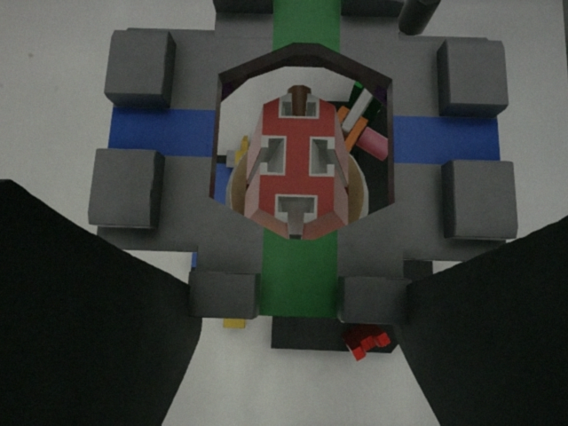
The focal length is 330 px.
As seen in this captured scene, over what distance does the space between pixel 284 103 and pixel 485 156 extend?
0.066 meters

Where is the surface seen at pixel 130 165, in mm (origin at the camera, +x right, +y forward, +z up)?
(-40, 86, 12)

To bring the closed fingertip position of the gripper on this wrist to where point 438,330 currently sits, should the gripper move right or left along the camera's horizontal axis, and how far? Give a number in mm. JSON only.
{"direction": "right", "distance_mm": 27}

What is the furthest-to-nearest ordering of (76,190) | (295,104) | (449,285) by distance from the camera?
(76,190) → (295,104) → (449,285)

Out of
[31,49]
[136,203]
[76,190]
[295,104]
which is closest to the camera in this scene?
[136,203]

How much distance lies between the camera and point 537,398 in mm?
40

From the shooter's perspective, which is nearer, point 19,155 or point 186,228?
point 186,228

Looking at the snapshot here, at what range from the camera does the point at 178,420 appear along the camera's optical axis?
9.89 inches

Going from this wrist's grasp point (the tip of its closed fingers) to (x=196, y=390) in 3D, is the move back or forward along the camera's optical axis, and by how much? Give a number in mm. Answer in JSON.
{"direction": "forward", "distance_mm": 168}

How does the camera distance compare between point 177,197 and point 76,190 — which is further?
point 76,190

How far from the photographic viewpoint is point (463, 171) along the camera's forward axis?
0.276 ft

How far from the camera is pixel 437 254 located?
3.46 inches

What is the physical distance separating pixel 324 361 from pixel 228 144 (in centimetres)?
19.5

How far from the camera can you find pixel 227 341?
0.259m

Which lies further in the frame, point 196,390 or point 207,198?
point 196,390

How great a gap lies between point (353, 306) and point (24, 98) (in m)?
0.351

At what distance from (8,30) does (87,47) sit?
7.6 centimetres

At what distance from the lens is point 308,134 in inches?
4.42

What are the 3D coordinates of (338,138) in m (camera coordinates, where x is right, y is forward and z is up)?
(0.021, 0.123, 0.028)

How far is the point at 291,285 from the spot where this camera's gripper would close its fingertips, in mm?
3

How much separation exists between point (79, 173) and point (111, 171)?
0.237 meters

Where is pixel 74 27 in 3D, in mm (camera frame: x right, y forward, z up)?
(-192, 305, 170)

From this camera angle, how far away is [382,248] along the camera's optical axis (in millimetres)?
88

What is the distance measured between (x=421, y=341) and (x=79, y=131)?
0.317 m

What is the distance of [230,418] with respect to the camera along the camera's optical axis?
250 millimetres

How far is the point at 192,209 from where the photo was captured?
0.299 feet

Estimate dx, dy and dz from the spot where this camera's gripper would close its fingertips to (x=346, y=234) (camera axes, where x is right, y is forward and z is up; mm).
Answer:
(13, 2, 12)
